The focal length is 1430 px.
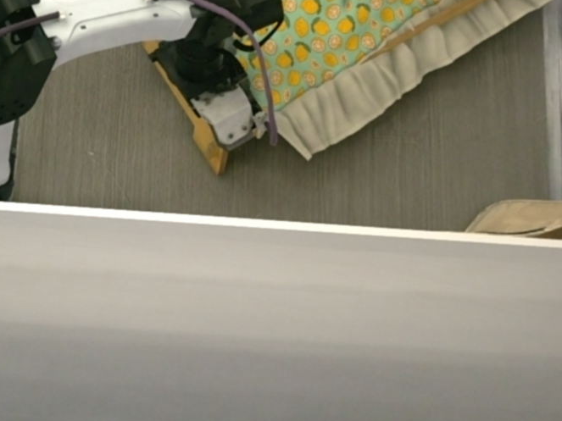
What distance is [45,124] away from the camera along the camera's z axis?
1.880m

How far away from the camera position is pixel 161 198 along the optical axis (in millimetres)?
1861

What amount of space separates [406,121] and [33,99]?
0.620 metres

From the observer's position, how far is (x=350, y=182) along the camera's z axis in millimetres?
1892

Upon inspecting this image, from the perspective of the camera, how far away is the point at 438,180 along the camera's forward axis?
1.904m

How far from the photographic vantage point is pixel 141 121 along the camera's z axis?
1.894 metres

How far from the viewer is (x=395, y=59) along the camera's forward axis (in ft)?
6.124

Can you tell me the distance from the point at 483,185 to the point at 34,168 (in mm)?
591

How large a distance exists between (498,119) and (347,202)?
241 mm

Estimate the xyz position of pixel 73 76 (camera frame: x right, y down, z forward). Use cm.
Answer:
(-27.7, -17.9, 190.7)

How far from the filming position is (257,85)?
70.10 inches

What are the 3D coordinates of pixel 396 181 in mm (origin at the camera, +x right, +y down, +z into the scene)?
(152, -38, 1898)

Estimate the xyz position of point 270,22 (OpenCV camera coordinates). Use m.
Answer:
(-0.012, -0.215, 1.645)

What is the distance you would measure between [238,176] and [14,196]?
0.292 m

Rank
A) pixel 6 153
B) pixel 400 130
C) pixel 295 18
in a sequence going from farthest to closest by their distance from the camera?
1. pixel 400 130
2. pixel 295 18
3. pixel 6 153

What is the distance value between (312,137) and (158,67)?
0.227m

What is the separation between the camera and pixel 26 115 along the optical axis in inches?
74.10

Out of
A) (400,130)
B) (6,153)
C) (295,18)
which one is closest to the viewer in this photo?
(6,153)

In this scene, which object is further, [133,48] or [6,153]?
[133,48]

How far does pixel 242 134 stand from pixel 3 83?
0.347m

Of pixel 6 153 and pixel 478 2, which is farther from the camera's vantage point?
pixel 478 2

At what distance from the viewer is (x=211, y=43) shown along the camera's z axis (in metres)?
1.585
